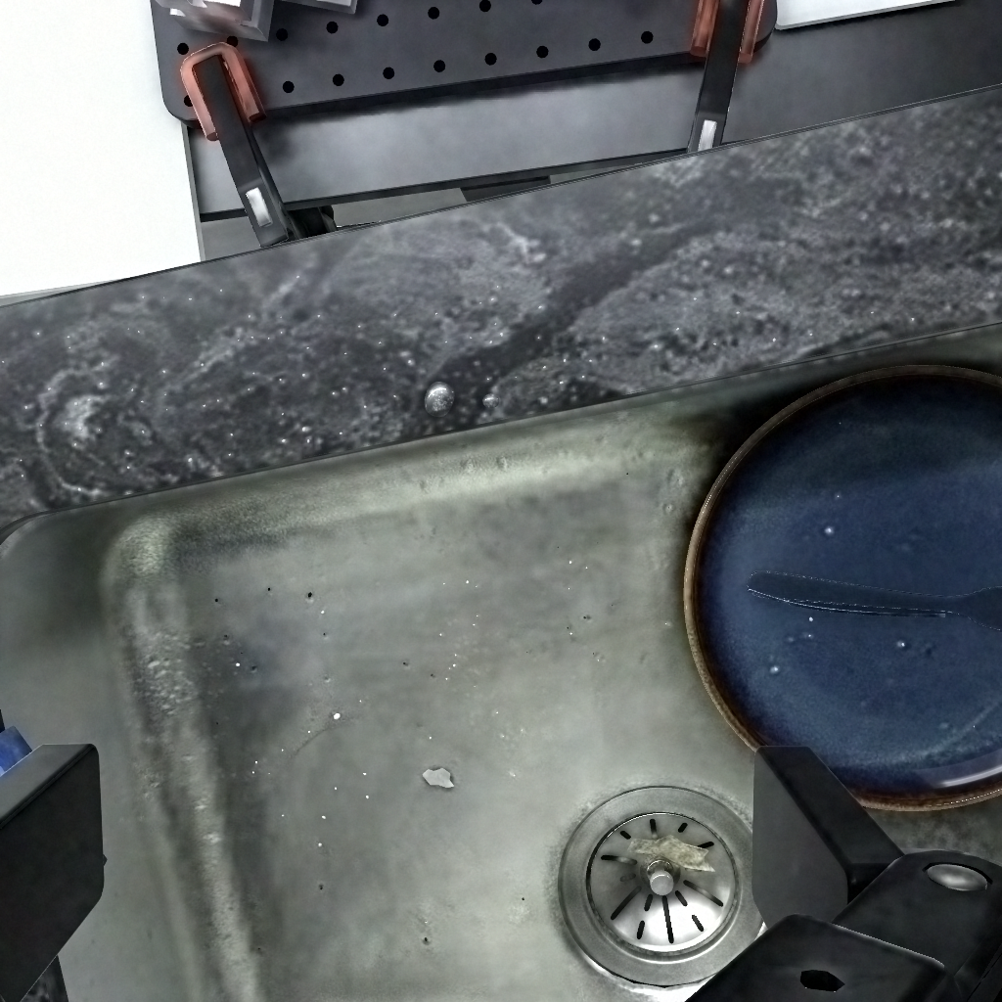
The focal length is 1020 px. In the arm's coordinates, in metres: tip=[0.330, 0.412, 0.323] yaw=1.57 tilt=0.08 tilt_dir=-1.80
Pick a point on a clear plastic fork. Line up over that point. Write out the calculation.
Clear plastic fork: pixel (982, 607)
Going straight down, the gripper lands at: (538, 518)
Gap right in the picture ≈ 0.224 m
Gap up in the picture ≈ -0.043 m
Picture right, in the arm's axes = (cos(yaw), sin(yaw)) = (cos(1.57), sin(1.57)) = (0.001, 1.000)
Picture up, in the arm's axes = (-sin(yaw), cos(yaw)) = (-1.000, 0.001)
Move = gap right · picture right + gap up · picture up = 0.224 · (0.001, 1.000) + (-0.043) · (-1.000, 0.001) = (0.043, 0.224) m
Goal = tip + move = (0.330, 0.412) + (0.043, 0.224) = (0.373, 0.636) m
Distance to move = √(0.043² + 0.224²) = 0.228 m
Lined up to begin with (within 0.02 m)? 0.228 ≥ 0.02, so no
